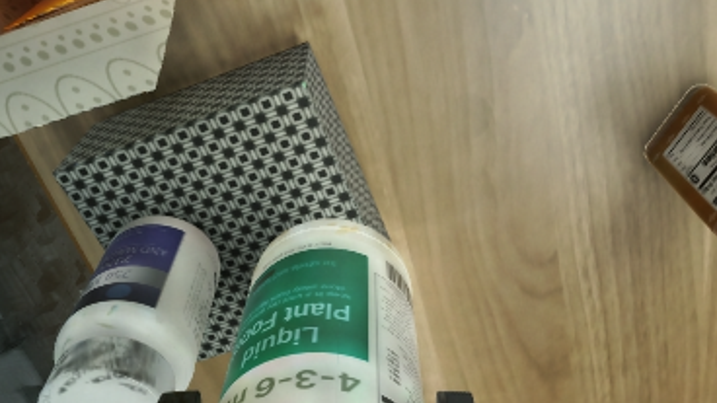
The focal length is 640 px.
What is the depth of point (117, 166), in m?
0.25
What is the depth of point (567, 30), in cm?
28.4
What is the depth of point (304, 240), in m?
0.15
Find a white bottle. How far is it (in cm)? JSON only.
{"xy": [139, 269], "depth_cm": 22.6}
